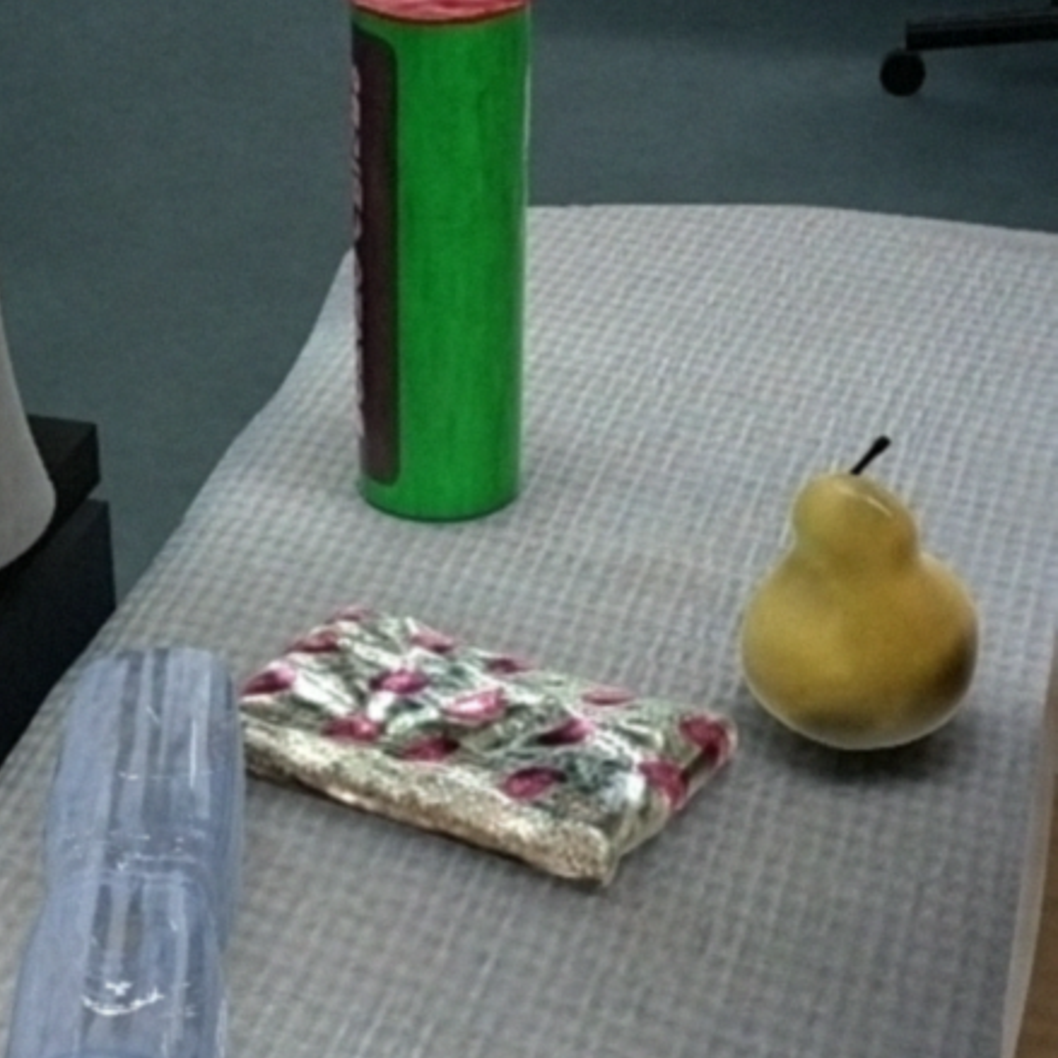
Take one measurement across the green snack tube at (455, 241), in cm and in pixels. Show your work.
Actual span ≈ 6.4 cm
Opposite edges: (354, 241), (525, 241)
Span in pixels = 525 - 354 = 171 px
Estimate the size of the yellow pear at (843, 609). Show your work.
Actual span ≈ 8.5 cm
Opposite edges: (793, 511), (910, 739)
Span in pixels = √((910 - 793)² + (739 - 511)²) = 256 px
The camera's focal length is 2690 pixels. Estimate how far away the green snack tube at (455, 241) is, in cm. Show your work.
Distance from the camera = focal length · actual span / span in pixels = 2690 · 6.4 / 171 = 100.7 cm
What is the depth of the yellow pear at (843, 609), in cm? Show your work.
Distance from the camera = focal length · actual span / span in pixels = 2690 · 8.5 / 256 = 89.3 cm
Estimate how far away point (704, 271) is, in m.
1.241
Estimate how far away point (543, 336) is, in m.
1.187
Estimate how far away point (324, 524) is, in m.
1.049
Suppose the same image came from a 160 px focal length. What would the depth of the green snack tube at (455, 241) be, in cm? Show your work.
Distance from the camera = focal length · actual span / span in pixels = 160 · 6.4 / 171 = 6.0 cm
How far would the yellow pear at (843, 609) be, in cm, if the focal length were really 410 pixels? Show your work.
Distance from the camera = focal length · actual span / span in pixels = 410 · 8.5 / 256 = 13.6 cm
